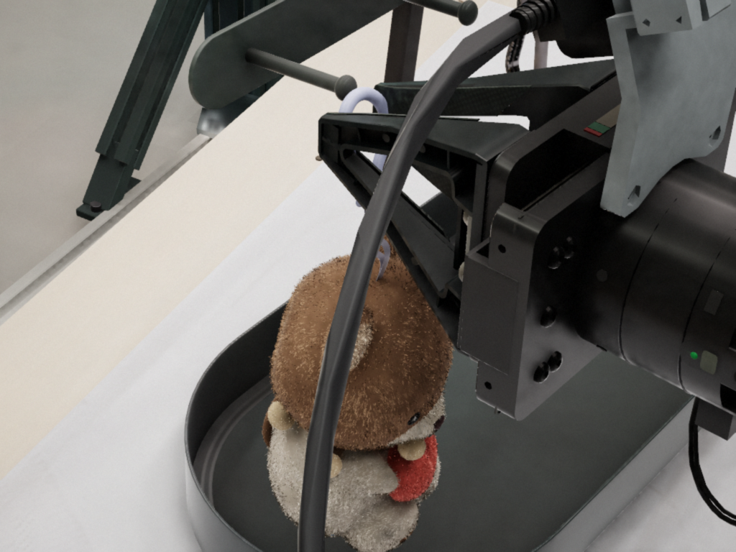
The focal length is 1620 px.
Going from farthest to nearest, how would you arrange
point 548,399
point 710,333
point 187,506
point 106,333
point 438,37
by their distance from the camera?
point 438,37, point 106,333, point 548,399, point 187,506, point 710,333

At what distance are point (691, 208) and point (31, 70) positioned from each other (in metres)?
1.734

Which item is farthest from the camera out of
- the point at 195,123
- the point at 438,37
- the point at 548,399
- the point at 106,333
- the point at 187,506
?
the point at 195,123

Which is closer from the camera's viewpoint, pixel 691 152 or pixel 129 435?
pixel 691 152

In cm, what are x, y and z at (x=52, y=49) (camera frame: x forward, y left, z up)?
(209.4, 40.8, 29.2)

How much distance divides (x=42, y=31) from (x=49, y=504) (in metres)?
1.604

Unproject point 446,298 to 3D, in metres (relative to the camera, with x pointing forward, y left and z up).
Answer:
(0.467, -0.023, -0.007)

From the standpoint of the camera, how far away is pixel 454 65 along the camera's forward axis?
0.363 metres

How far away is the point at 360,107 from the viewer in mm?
874

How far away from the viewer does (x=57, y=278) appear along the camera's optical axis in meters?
0.749

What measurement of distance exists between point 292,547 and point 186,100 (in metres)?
1.467

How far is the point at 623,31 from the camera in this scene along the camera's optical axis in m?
0.387

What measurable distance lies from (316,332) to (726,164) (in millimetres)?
373

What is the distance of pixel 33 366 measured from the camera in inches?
27.59

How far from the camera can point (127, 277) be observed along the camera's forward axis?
751 millimetres

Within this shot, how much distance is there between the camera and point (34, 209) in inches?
71.71

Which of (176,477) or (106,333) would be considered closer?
(176,477)

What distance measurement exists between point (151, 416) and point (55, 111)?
1.387 meters

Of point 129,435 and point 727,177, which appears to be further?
point 129,435

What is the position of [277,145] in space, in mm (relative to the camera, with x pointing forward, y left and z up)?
(842, 47, 68)

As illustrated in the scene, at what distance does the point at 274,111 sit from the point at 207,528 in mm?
340

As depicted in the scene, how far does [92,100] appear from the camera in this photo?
2.003 m

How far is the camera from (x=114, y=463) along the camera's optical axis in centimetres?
62.8
